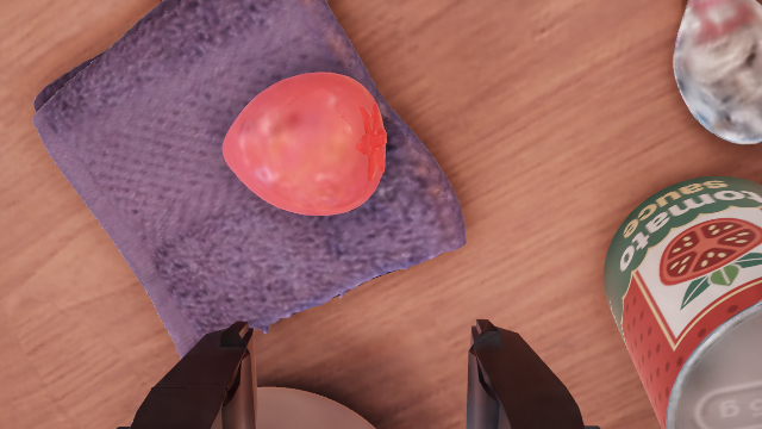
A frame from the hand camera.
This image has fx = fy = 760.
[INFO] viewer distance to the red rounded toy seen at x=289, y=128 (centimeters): 19
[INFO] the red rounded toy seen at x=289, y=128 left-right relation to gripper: left
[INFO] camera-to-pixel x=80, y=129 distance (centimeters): 23
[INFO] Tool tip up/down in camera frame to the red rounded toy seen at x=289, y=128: up
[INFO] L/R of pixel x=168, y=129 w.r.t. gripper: left
